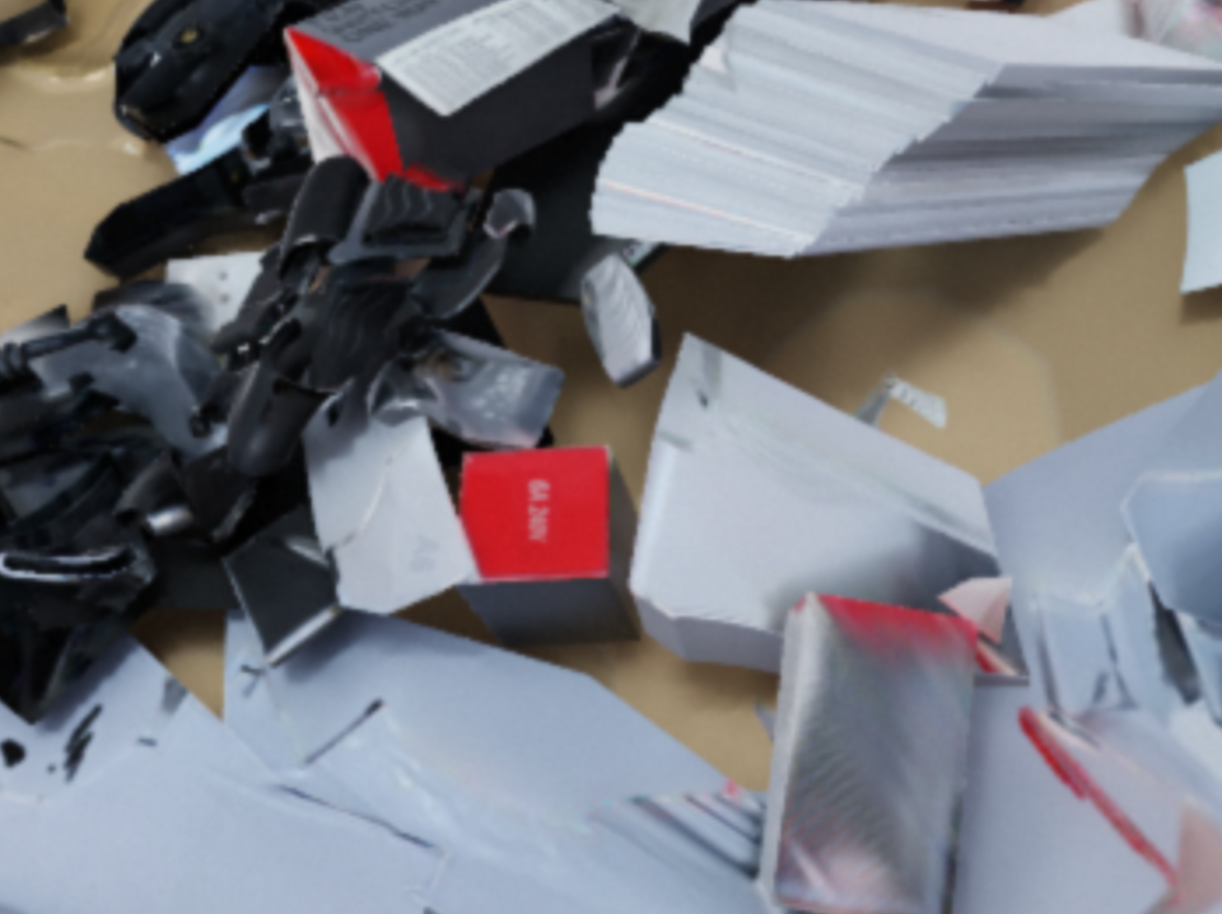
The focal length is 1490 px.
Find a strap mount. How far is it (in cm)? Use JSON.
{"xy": [99, 569], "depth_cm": 55.1}
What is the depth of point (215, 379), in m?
0.572
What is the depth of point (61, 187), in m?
0.747
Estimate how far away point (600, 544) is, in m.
0.499
